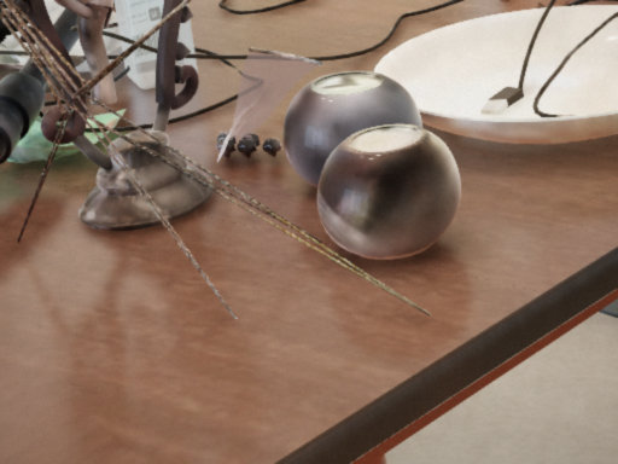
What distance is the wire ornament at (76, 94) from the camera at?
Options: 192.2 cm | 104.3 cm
104.3 cm

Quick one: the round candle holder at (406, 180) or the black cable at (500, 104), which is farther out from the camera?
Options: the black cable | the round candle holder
the black cable

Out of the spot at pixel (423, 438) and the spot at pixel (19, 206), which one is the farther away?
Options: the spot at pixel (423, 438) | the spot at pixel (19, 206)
the spot at pixel (423, 438)

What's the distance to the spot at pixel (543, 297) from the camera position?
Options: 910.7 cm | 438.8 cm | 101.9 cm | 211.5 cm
101.9 cm

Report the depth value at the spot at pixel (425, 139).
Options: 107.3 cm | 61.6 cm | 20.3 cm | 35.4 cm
107.3 cm

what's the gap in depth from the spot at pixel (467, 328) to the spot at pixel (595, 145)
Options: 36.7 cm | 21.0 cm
21.0 cm

